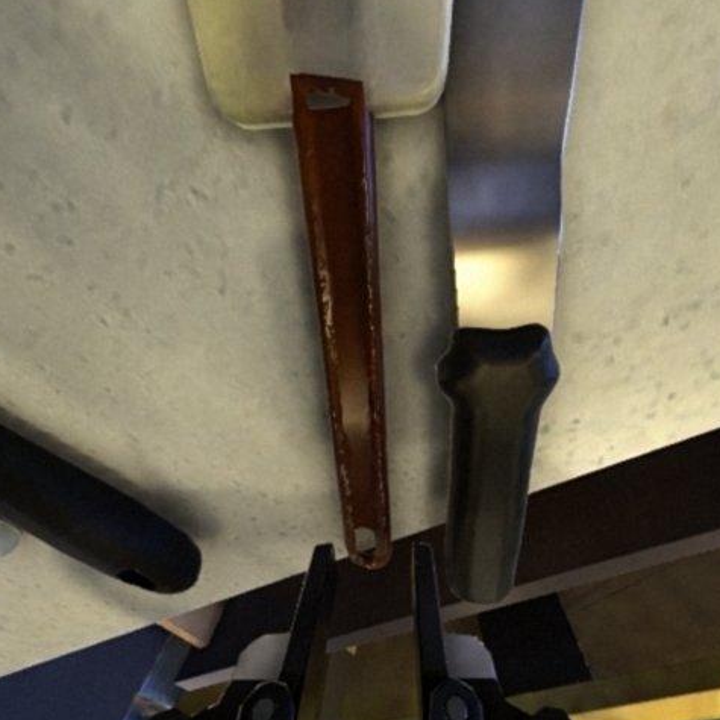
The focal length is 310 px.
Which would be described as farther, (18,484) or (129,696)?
(129,696)

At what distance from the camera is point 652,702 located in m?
0.197

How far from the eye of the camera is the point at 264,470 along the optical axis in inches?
5.02

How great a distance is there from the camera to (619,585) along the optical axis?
30.0cm

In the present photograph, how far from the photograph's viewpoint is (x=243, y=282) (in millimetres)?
100

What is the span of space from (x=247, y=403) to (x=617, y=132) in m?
0.130

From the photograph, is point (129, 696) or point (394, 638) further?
point (394, 638)

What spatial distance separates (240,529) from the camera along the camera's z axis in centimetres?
14.3

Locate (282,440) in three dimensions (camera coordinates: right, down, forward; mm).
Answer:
(-27, 33, 121)

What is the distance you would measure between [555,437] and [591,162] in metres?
0.085

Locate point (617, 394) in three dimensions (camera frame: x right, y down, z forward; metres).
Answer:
(0.091, 0.014, 0.098)

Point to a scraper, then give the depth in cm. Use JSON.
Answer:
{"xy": [275, 12], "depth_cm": 7.0}

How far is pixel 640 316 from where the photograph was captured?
88 mm

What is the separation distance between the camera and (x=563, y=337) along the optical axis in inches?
3.67

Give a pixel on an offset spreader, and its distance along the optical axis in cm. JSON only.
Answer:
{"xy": [525, 96], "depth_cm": 7.3}

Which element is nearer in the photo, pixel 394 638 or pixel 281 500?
pixel 281 500

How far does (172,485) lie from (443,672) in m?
0.122

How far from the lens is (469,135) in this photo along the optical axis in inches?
3.06

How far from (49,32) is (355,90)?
0.068m
